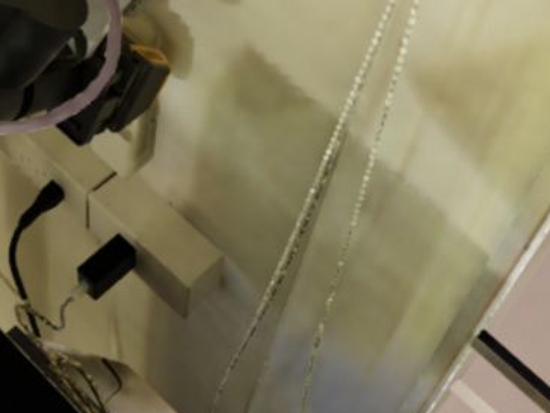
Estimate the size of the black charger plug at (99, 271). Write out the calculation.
Physical span ≈ 6.7 cm
Endpoints: (71, 297), (131, 245)
Span in pixels = √((131 - 71)² + (297 - 245)²) = 79 px
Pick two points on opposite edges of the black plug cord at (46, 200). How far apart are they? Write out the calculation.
Physical span ≈ 4.6 cm
Endpoints: (22, 224), (60, 187)
Span in pixels = √((60 - 22)² + (224 - 187)²) = 53 px
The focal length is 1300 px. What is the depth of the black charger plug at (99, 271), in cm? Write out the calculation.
Distance from the camera = focal length × physical span / span in pixels = 1300 × 6.7 / 79 = 110.3 cm
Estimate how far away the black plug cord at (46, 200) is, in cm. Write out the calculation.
Distance from the camera = focal length × physical span / span in pixels = 1300 × 4.6 / 53 = 112.8 cm
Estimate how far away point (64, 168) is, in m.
1.124
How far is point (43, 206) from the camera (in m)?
1.142
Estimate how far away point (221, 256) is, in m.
1.098
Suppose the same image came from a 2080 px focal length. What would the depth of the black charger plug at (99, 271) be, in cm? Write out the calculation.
Distance from the camera = focal length × physical span / span in pixels = 2080 × 6.7 / 79 = 176.4 cm
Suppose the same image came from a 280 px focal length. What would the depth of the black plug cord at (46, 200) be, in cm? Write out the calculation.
Distance from the camera = focal length × physical span / span in pixels = 280 × 4.6 / 53 = 24.3 cm
